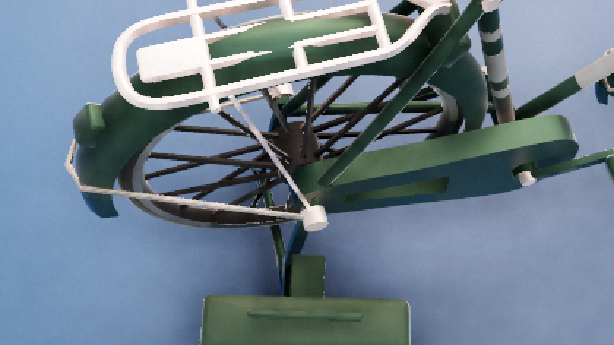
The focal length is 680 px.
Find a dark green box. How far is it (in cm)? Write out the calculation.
Position in the image: (291, 329)
Edge pixels: (201, 314), (410, 319)
Size in the image = sqrt((410 - 201)**2 + (319 - 314)**2) = 209 px
Physical size ~ 4.0 cm
Depth = focal length * physical size / size in the image = 680 * 4.0 / 209 = 13.0 cm
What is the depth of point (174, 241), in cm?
16.9
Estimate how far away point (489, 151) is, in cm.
12.8
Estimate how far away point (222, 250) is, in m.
0.169
